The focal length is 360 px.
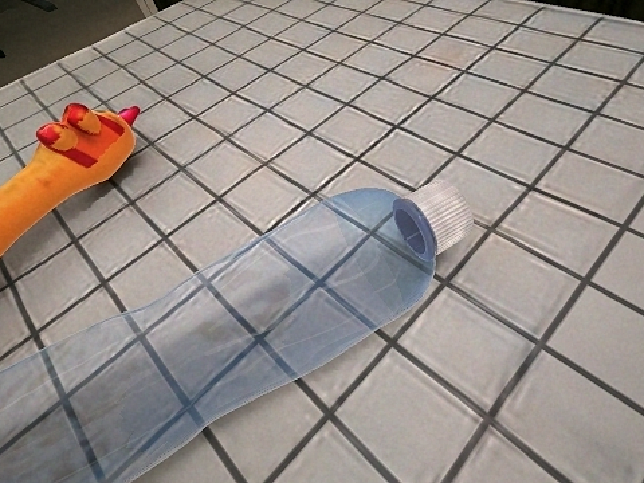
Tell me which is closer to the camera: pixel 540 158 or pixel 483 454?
pixel 483 454

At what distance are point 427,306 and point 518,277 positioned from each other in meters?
0.045

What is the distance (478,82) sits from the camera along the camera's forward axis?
0.249 metres

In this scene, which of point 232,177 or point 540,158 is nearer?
point 540,158

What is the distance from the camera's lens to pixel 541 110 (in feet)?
0.717

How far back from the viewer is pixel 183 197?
0.243 meters

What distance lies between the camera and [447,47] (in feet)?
0.932

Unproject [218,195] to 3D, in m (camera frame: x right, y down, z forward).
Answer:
(-0.063, -0.029, 0.238)

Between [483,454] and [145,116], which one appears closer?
[483,454]

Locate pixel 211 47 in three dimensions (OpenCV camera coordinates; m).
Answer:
(-0.105, -0.188, 0.368)

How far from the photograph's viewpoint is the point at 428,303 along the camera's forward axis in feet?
0.531

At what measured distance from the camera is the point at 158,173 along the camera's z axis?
0.866ft

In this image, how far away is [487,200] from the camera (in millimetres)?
188

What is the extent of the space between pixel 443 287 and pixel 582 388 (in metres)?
0.065

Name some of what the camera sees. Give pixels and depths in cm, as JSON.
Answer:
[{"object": "orange rubber chicken", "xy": [47, 177], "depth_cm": 23.0}, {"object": "clear blue plastic bottle", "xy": [283, 326], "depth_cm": 11.8}]

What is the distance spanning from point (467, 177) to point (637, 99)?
0.124 metres

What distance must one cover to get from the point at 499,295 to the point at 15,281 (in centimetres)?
26.5

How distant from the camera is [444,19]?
31.1 centimetres
